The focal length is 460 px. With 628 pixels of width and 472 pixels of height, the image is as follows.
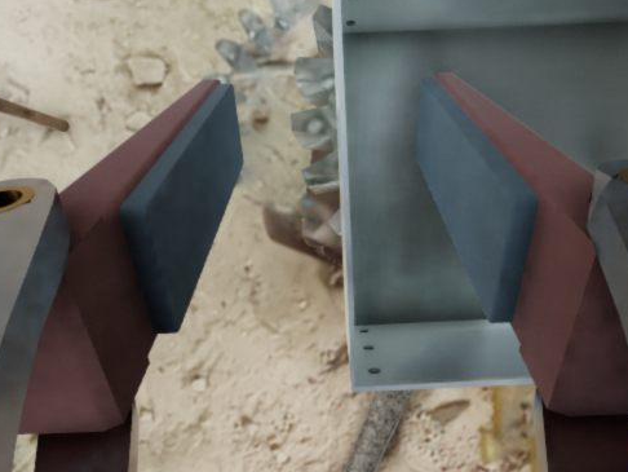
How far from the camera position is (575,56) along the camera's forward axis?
0.130 m

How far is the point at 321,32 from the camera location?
0.459 ft

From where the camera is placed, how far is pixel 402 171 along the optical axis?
134mm

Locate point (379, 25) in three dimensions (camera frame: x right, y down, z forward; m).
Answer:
(0.019, -0.060, 0.128)

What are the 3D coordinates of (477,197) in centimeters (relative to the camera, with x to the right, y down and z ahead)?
(2.3, -0.6, 6.4)

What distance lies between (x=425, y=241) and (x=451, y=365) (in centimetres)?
4.6

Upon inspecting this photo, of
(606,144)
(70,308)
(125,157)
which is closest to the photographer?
(70,308)

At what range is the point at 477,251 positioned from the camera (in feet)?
0.215

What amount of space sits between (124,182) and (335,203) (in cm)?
22.3

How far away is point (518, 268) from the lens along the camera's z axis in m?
0.056

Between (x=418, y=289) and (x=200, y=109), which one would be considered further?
(x=418, y=289)

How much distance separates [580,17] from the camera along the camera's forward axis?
0.126 meters

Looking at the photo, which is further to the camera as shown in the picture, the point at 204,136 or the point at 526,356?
the point at 204,136

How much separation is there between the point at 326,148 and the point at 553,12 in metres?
0.079

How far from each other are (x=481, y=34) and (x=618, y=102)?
45mm

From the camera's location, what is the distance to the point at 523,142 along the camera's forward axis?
0.063 m

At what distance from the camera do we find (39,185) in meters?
0.046
